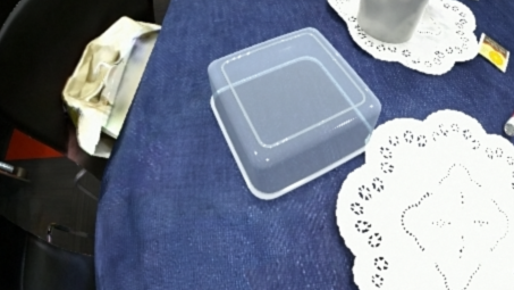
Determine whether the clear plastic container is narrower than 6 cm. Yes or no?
No

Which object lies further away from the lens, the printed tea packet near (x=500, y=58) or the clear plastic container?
The printed tea packet lies farther out.

